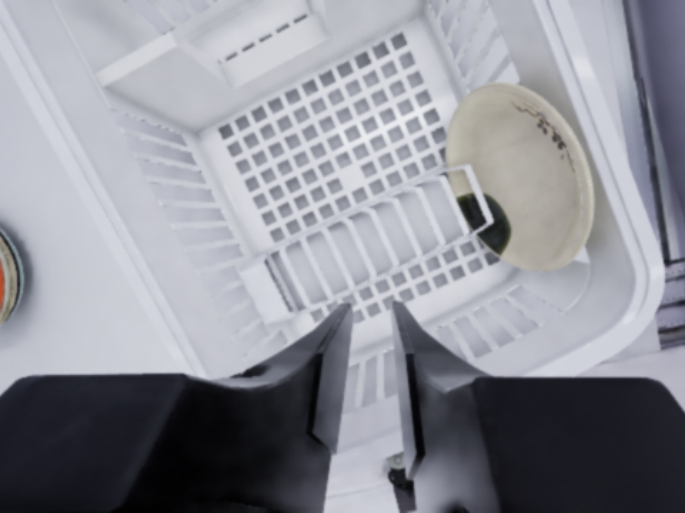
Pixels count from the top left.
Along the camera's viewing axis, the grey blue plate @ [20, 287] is 15.4 inches out.
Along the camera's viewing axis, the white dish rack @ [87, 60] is 9.8 inches out.
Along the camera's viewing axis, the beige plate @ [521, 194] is 9.0 inches out.
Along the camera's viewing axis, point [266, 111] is 12.8 inches out.
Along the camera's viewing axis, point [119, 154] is 9.4 inches out.
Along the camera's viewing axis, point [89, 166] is 8.4 inches out.
